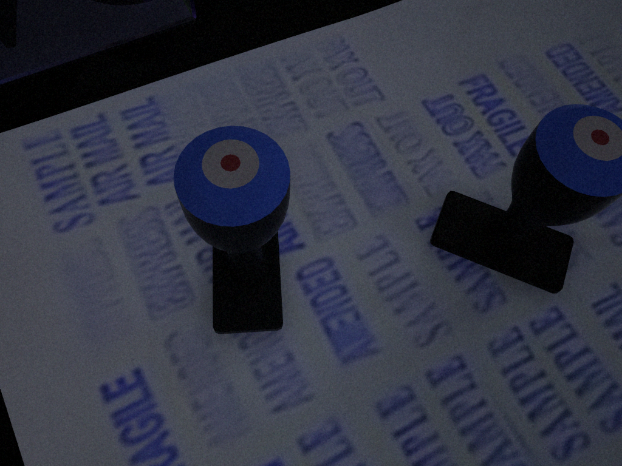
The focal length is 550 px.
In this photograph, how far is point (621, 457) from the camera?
0.468 feet

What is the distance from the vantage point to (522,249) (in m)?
0.156

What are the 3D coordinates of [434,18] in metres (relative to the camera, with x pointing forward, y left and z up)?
(0.204, -0.046, 0.080)

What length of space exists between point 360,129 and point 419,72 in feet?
0.109

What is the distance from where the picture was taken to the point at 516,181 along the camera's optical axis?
124mm

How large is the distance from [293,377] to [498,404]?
5.6 cm

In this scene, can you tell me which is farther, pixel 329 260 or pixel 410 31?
pixel 410 31

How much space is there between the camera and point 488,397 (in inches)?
5.81

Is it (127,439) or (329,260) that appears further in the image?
(329,260)

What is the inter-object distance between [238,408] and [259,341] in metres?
0.018

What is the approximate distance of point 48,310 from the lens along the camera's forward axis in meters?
0.149

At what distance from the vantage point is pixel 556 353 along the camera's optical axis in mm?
153

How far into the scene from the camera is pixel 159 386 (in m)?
0.144

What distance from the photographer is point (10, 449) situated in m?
0.138

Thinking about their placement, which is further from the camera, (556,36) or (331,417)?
(556,36)

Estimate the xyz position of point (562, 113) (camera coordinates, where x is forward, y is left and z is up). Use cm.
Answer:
(11.4, -5.3, 2.5)

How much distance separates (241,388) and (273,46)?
117mm
